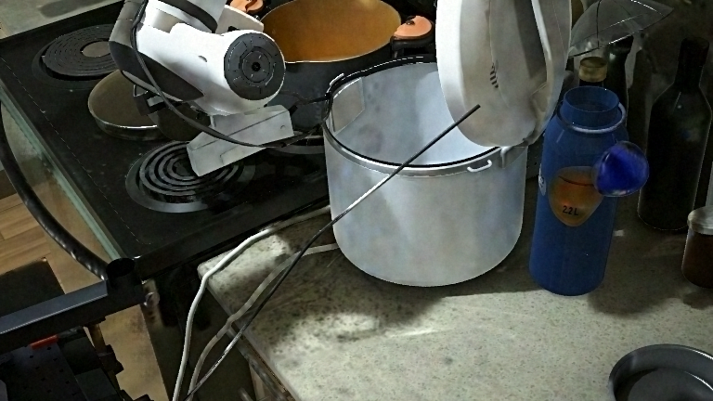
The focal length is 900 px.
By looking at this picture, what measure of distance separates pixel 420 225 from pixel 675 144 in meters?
0.348

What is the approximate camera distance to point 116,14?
1793 mm

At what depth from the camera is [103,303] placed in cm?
69.7

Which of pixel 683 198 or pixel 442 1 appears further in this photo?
pixel 683 198

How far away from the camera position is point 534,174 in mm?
1349

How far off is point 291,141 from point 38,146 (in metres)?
0.719

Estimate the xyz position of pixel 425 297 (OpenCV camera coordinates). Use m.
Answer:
(0.090, 0.126, 1.167)

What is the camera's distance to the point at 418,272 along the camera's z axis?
3.740 feet

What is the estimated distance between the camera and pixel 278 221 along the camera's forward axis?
4.246 ft

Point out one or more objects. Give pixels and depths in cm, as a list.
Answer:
- dark bottle (685, 119): 112.1 cm
- large blue water bottle (566, 243): 108.8 cm
- white power cord (294, 220): 130.0 cm

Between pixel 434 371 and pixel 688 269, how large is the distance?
35.7cm

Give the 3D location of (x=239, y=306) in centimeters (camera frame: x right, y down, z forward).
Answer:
(-15.4, 13.9, 117.8)

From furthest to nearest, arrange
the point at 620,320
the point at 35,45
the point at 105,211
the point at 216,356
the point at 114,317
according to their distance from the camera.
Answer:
the point at 35,45 → the point at 114,317 → the point at 216,356 → the point at 105,211 → the point at 620,320

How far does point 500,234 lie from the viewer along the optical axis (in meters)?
1.144

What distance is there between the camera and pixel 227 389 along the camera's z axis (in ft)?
4.635

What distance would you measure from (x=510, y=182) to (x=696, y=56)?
269 mm

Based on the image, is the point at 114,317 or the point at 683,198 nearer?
the point at 683,198

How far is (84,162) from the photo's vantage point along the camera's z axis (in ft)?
4.560
